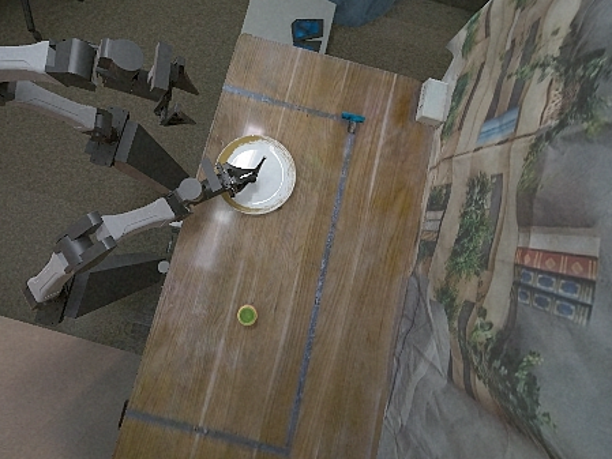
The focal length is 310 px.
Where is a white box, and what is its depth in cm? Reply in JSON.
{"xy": [435, 105], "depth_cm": 103.8}
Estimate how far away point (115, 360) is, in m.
1.613
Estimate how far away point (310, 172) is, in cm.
103.7
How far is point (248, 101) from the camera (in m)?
1.066
